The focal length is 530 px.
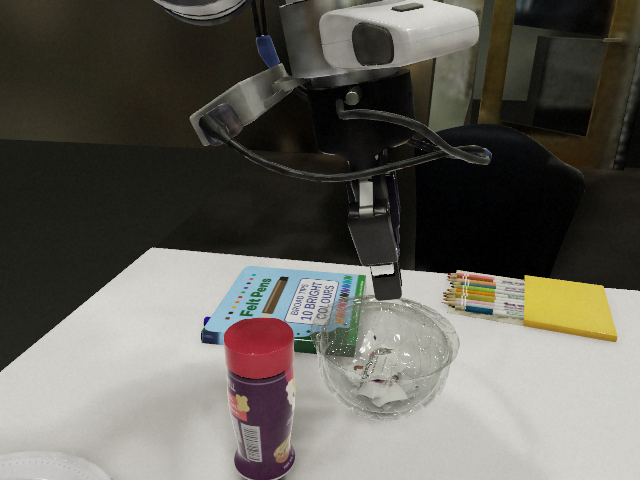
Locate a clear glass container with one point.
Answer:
[385, 351]

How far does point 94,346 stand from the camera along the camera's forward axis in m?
0.575

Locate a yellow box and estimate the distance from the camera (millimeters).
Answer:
(558, 310), 627 millimeters

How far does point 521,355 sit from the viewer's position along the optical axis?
1.842 ft

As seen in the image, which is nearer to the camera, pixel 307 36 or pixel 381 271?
pixel 307 36

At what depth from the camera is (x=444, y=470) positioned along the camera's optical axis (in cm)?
42.0

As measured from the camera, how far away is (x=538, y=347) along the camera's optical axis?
575 millimetres

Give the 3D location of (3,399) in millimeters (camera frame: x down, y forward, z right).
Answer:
(148, 496, -294)

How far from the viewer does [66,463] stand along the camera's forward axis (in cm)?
41.1

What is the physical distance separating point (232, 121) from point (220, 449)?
274 mm

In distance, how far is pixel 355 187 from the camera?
370 mm

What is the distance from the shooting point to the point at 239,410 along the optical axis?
0.381 metres

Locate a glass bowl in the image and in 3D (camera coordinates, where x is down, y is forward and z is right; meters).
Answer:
[362,399], at (0.132, 0.442, 0.035)

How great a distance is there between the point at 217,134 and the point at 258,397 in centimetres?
18.4

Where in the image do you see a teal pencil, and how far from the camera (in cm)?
[495,313], 62.8 cm

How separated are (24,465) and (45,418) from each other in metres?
0.066

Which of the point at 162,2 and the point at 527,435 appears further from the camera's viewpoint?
the point at 527,435

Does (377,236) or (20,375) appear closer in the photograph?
(377,236)

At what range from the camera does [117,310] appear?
0.645m

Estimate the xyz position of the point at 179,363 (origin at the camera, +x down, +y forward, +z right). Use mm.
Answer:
(127, 548, -144)

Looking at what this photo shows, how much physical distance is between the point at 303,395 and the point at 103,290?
0.335 m
